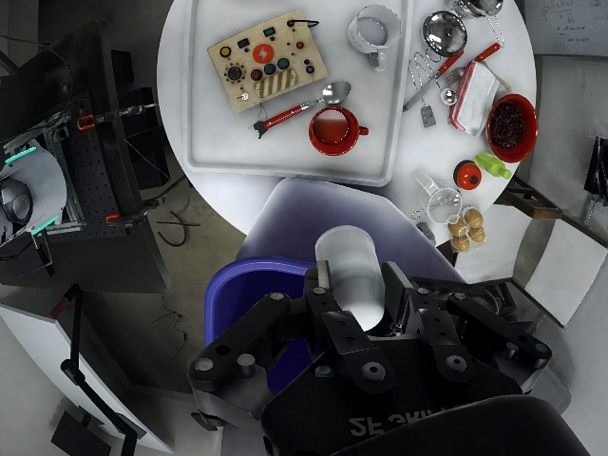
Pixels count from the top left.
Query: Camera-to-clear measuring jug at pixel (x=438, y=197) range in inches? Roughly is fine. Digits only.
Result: 25
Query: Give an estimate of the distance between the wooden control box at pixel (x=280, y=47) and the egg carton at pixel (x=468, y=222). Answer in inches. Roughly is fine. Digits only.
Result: 22
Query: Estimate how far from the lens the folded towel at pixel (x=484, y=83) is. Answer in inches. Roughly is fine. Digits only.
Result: 18
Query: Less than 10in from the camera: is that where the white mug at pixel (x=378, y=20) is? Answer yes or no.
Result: No.
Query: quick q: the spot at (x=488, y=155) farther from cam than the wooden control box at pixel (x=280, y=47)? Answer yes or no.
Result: Yes.
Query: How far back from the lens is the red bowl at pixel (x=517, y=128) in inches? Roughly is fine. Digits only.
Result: 20
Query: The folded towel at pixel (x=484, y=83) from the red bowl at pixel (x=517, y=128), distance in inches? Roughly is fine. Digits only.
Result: 6
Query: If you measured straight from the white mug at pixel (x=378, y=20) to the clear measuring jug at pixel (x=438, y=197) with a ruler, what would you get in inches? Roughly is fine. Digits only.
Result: 17
